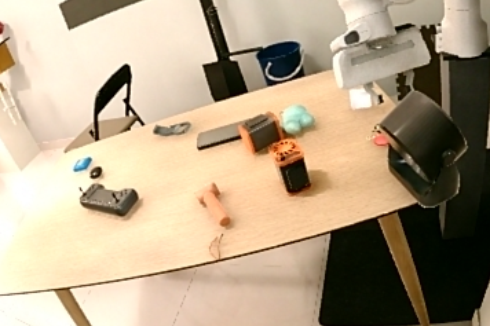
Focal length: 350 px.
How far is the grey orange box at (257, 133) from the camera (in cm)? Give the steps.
Real size ≈ 10.0 cm
Edge pixels: (243, 141), (279, 123)
Size in pixels = √((279 − 243)² + (141 − 123)²) = 40 px
Distance from the camera = focal length × real size ÷ size in pixels = 350 × 10.0 ÷ 40 = 87.5 cm
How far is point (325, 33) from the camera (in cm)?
214.1
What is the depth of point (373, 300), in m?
1.241
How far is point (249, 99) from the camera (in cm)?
118.9
